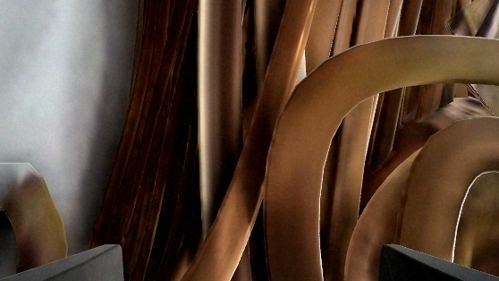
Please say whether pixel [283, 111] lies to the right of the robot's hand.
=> Yes.
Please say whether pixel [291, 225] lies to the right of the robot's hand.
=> Yes.
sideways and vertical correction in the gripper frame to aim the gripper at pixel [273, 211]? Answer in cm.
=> Move the gripper 0.8 centimeters right and 1.5 centimeters down.
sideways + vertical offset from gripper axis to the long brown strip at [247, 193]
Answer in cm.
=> Go 0.1 centimeters left and 1.3 centimeters down.
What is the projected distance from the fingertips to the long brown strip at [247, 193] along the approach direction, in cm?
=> 6.8 centimeters in the pointing direction.
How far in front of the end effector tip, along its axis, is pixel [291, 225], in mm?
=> Something like 57 millimeters.
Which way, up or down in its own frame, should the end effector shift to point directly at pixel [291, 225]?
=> Shift down.
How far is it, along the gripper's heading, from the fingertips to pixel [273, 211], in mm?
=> 58 millimeters ahead.
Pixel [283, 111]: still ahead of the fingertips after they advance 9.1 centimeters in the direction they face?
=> No.
